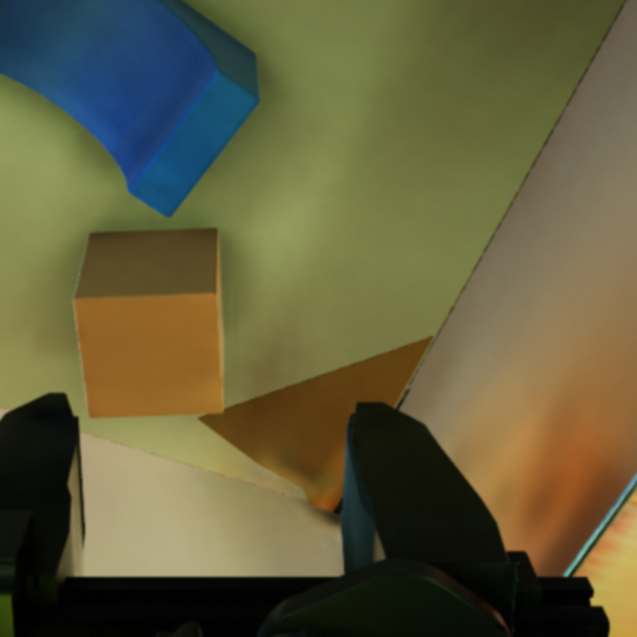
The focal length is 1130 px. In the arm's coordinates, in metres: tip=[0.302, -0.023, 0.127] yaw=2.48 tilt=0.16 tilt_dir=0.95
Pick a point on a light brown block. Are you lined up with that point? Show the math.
Light brown block: at (153, 327)
Spot straight below the gripper: (218, 317)
Gap right in the picture ≈ -0.013 m
Gap up in the picture ≈ -0.001 m
Picture right, in the arm's axes = (cos(yaw), sin(yaw)) = (cos(2.48), sin(2.48)) = (-0.789, 0.614)
Picture up, in the arm's axes = (-sin(yaw), cos(yaw)) = (-0.614, -0.789)
Move = gap right × picture right + gap up × picture up = -0.013 × (-0.789, 0.614) + (-0.001) × (-0.614, -0.789) = (0.011, -0.007) m
New position = tip + move = (0.302, -0.023) + (0.011, -0.007) = (0.313, -0.030) m
Length of the move = √(0.011² + (-0.007)²) = 0.013 m
Lined up (within 0.02 m)? 0.013 < 0.02, so yes
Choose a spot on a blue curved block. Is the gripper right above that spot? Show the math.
Blue curved block: at (196, 88)
Spot straight below the gripper: (218, 317)
Gap right in the picture ≈ -0.003 m
Gap up in the picture ≈ 0.047 m
Picture right, in the arm's axes = (cos(yaw), sin(yaw)) = (cos(2.48), sin(2.48)) = (-0.789, 0.614)
Picture up, in the arm's axes = (-sin(yaw), cos(yaw)) = (-0.614, -0.789)
Move = gap right × picture right + gap up × picture up = -0.003 × (-0.789, 0.614) + 0.047 × (-0.614, -0.789) = (-0.026, -0.039) m
New position = tip + move = (0.302, -0.023) + (-0.026, -0.039) = (0.276, -0.062) m
Length of the move = √((-0.026)² + (-0.039)²) = 0.047 m
Lined up (within 0.02 m)? 0.047 ≥ 0.02, so no
